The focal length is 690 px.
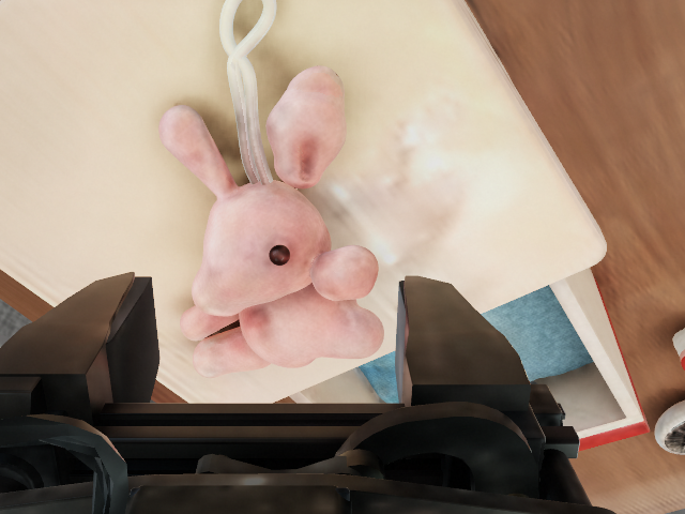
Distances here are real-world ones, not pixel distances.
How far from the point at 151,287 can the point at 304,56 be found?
0.211 feet

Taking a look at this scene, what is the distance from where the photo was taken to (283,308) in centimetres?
18.6

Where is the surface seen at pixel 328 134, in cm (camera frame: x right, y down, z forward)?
(-0.3, -2.7, 15.1)

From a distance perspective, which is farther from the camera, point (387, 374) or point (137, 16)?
point (387, 374)

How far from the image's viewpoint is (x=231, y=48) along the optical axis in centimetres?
15.2

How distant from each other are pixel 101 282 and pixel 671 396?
0.386 m

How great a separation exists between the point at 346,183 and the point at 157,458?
0.098 metres

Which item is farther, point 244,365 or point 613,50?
point 613,50

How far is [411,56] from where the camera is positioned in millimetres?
160

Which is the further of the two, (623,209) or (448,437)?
(623,209)

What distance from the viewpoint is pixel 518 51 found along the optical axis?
0.271 m

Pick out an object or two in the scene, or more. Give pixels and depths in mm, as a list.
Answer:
- pink plush toy [302, 319]: 186 mm

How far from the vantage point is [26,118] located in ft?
0.563

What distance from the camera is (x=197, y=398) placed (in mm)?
252

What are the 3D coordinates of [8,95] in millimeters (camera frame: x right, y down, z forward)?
(-83, -40, 167)

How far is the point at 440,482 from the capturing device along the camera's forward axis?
0.107 meters

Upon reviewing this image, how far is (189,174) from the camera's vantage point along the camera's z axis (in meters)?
0.183

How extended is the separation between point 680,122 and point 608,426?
131 mm
